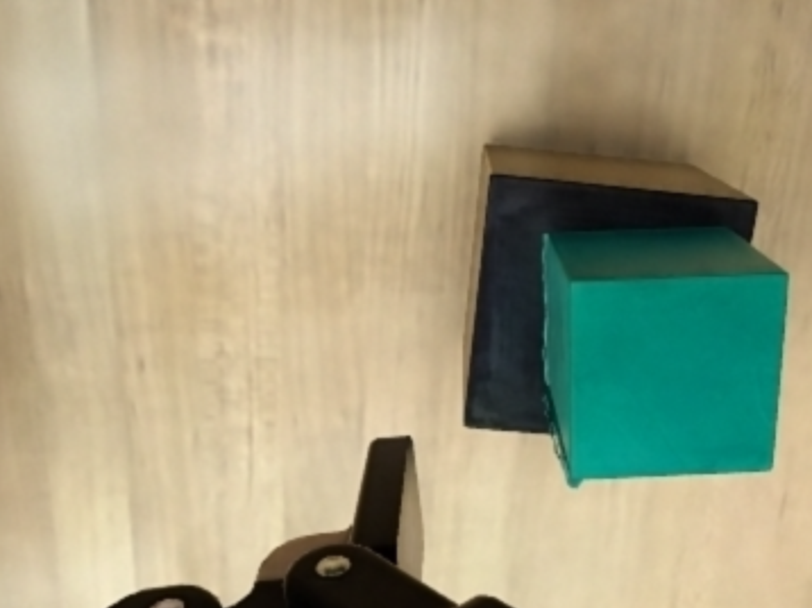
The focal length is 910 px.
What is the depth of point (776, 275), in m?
0.180
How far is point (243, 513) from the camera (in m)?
0.320
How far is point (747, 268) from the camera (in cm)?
18.3
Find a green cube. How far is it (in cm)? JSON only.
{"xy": [695, 389], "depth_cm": 18.8}
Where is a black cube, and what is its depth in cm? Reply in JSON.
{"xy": [511, 230], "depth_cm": 22.1}
